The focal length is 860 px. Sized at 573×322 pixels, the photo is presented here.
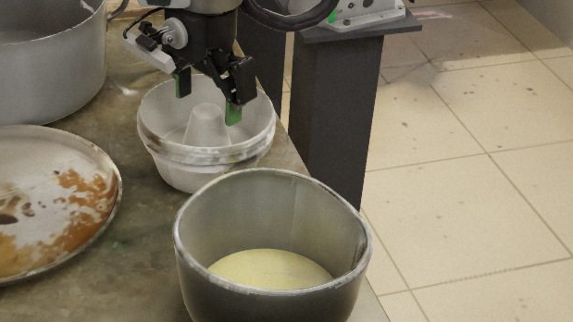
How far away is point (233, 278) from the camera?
3.424 feet

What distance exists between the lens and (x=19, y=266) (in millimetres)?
1047

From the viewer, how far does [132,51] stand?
1053mm

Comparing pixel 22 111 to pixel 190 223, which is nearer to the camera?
pixel 190 223

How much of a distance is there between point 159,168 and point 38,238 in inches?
7.50

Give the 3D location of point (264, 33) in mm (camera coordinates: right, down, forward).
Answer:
(-58, -332, 2235)

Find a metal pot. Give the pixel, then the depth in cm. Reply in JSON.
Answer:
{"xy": [282, 247], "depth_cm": 108.8}

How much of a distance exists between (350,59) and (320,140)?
0.191 m

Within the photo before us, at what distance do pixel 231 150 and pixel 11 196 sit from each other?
1.011 feet

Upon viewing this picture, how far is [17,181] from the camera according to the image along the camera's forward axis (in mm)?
1180

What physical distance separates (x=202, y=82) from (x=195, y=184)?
0.173 m

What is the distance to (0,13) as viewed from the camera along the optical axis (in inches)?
58.17

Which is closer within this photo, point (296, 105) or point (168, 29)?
point (168, 29)

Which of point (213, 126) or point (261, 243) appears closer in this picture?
point (261, 243)

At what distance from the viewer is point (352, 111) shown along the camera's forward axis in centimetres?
175.1

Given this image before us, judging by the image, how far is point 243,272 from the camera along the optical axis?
3.453 ft

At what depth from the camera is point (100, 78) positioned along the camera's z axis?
135.2cm

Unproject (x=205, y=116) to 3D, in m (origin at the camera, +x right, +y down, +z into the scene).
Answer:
(-0.111, -0.061, 1.169)
